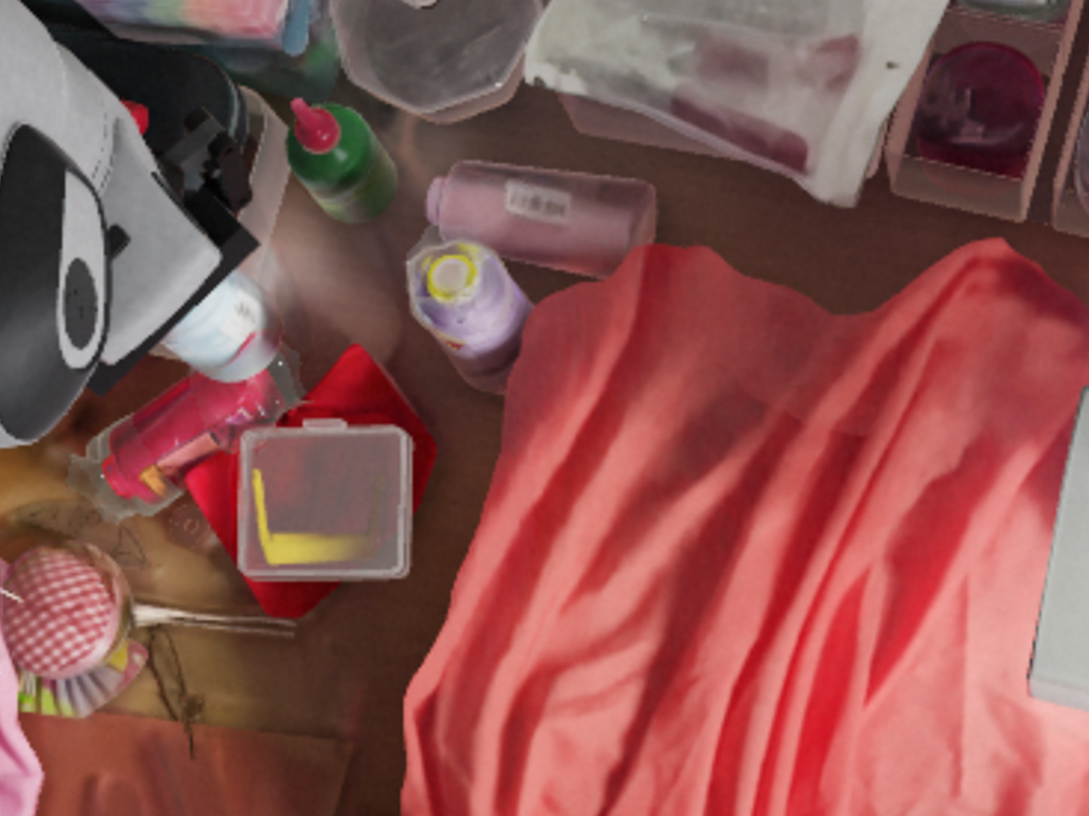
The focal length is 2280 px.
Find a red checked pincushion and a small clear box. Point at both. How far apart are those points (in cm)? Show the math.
Red checked pincushion: pixel (48, 583), depth ≈ 122.8 cm
Small clear box: pixel (351, 529), depth ≈ 117.2 cm
Gap across the image ≈ 16.8 cm
Depth gap = 122.8 − 117.2 = 5.6 cm
Straight-line distance = √(gap across the image² + depth gap²) = √(16.8² + 5.6²) = 17.7 cm
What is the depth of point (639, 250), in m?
1.158
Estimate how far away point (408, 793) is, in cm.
110.9
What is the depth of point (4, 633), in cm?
122.9
